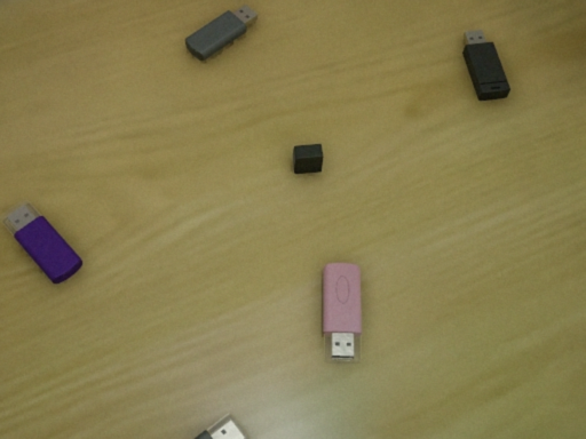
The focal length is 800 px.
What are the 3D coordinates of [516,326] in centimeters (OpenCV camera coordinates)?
(12.1, 5.8, 43.5)

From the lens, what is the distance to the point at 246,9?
0.525 metres

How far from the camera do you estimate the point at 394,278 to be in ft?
1.464

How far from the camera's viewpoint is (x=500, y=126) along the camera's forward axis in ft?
1.635

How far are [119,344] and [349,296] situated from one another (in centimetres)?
12.4

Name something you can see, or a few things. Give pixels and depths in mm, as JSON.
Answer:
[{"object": "black usb drive", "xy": [484, 66], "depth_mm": 508}, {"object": "small black block", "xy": [306, 159], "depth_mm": 461}, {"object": "purple usb drive", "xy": [54, 253], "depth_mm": 436}, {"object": "blue-gray usb drive", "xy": [212, 36], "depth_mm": 511}, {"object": "pink usb drive", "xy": [340, 295], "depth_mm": 431}, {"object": "clear usb drive cap", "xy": [339, 348], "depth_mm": 417}]

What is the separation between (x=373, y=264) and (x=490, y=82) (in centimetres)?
14.5

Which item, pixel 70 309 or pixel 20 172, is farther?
pixel 20 172

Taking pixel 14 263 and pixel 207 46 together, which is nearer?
pixel 14 263

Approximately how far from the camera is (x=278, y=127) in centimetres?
49.1

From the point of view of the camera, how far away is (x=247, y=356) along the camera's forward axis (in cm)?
42.1

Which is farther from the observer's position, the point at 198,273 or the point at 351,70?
the point at 351,70

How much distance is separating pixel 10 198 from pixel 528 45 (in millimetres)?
341

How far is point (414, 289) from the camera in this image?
443 millimetres

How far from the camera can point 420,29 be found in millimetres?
533

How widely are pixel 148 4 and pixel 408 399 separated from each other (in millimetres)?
307

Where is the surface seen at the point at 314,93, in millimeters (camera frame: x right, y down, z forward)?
(13, -79, 505)

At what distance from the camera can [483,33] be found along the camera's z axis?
0.534 metres
